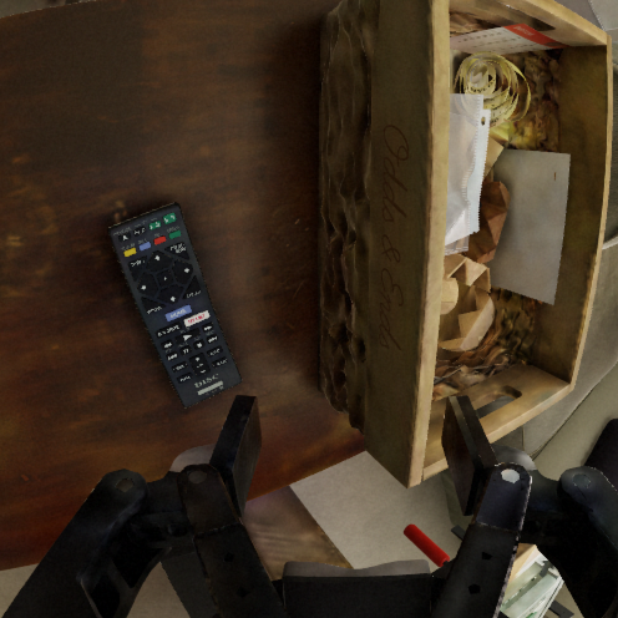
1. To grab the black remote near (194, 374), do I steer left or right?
left
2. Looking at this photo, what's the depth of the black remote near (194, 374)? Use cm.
26.1
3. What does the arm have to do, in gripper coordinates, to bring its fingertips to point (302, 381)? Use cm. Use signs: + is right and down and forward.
[-3.6, 9.1, 16.2]
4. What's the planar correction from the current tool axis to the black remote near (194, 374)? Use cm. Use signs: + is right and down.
[-10.0, 5.1]
